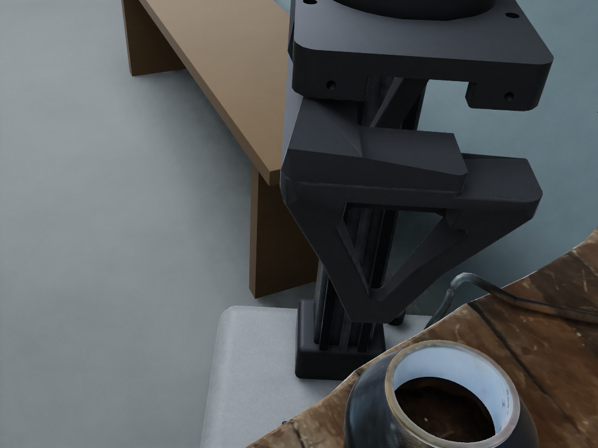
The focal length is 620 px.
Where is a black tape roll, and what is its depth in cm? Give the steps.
Position in the image: (433, 361)
Edges: (349, 394), (518, 394)
Size in the image = 518 - 349 = 169 px
Real size ≈ 6.7 cm
Depth = focal length × real size / size in the image = 620 × 6.7 / 169 = 24.6 cm
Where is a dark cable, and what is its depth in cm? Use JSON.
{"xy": [442, 310], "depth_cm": 35.9}
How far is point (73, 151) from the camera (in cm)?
200.0
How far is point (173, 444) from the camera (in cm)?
124.3
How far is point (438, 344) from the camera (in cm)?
26.0
